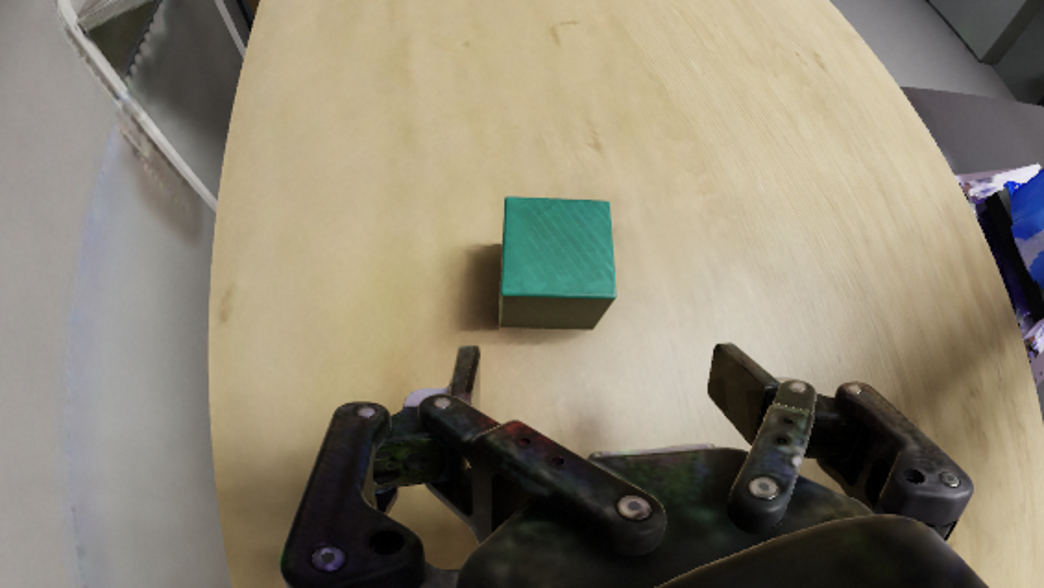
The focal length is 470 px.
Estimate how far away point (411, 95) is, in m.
0.31
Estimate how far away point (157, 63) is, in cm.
71.0
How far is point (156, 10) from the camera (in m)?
0.69
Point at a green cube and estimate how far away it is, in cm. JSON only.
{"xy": [546, 257], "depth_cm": 20.4}
